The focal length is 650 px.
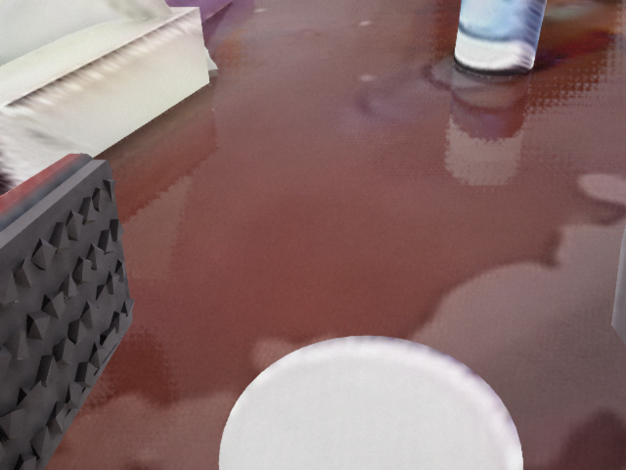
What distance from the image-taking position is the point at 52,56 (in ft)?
0.958

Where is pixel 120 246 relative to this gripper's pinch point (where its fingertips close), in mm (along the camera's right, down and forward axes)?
(-34, 0, 1)

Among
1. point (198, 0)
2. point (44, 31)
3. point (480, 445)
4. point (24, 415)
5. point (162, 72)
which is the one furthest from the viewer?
point (198, 0)

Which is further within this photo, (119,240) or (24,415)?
(119,240)

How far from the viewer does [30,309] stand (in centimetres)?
6.6

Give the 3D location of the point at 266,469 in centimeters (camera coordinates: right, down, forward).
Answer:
(-0.6, 2.9, 8.2)

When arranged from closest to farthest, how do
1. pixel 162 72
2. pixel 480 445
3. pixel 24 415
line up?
1. pixel 24 415
2. pixel 480 445
3. pixel 162 72

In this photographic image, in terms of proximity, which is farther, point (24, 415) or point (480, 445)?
point (480, 445)

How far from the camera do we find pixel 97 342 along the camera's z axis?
83 mm

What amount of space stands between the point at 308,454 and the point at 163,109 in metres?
0.278

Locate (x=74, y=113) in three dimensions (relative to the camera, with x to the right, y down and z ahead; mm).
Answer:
(-104, -53, 285)

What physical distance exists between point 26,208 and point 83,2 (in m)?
0.274

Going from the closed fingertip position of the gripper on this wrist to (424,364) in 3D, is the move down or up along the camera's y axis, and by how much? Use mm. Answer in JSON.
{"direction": "down", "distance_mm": 18}

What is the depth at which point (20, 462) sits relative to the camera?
0.063 metres

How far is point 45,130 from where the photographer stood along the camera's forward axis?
0.899 feet

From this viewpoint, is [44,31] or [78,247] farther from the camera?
[44,31]

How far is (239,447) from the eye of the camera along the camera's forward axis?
0.084 meters

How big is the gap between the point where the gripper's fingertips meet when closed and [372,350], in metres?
0.018

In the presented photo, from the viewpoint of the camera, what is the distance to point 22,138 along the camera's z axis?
265 mm

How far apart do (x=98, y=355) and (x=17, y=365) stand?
18mm

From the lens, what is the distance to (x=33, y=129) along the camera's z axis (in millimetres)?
269

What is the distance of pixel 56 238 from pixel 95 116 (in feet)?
0.797

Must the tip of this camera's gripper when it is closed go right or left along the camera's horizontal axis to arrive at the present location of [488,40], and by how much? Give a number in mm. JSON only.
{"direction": "right", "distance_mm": 86}

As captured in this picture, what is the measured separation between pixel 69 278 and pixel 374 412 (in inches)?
1.72

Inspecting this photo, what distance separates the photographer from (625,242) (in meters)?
0.088

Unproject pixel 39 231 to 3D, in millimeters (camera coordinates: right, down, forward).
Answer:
(-28, 0, 68)
